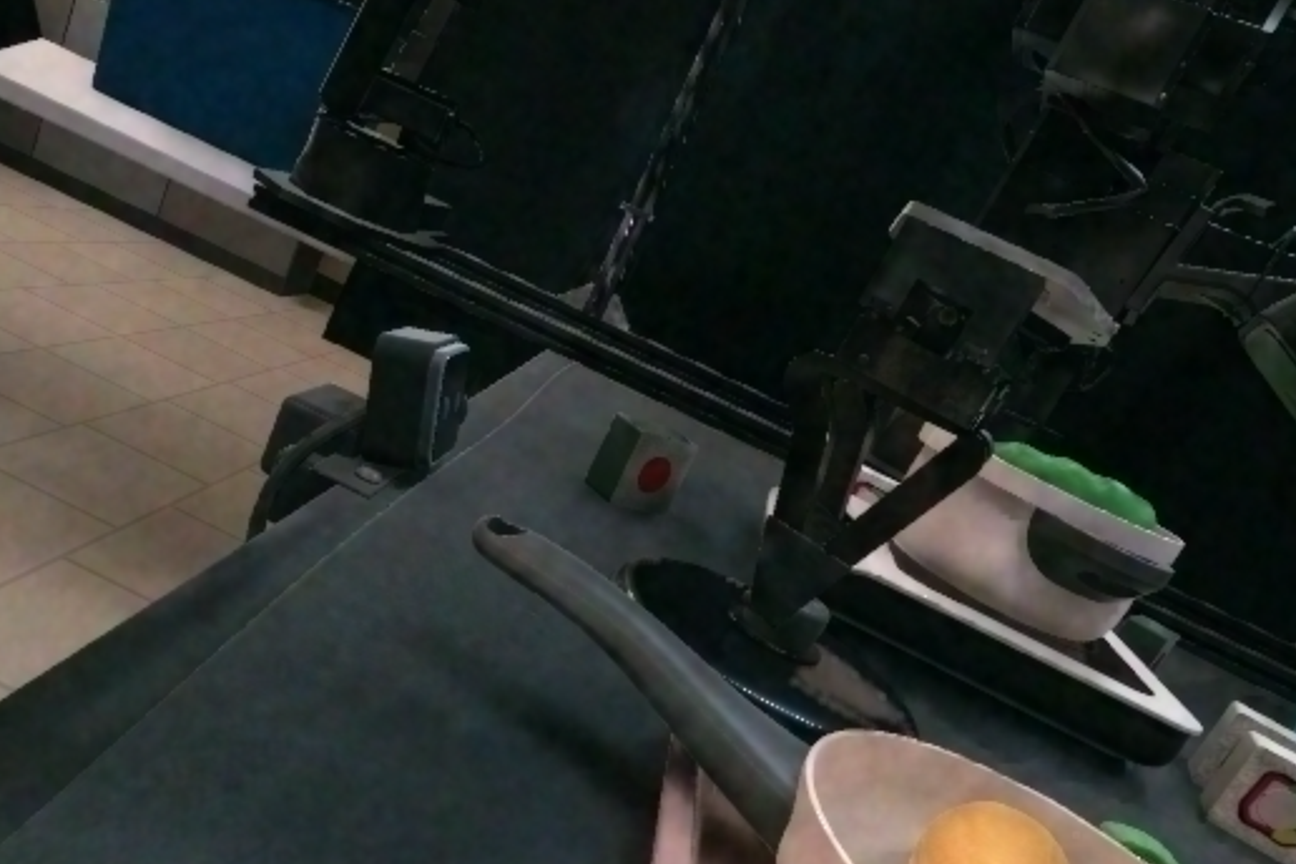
1. The small block at x=626, y=470 width? Reply in plain English.
Somewhere near 4.2 cm.
2. Could you estimate how far the small block at x=626, y=470 is from the camera? Reply in plain English.
The depth is 44.5 cm.
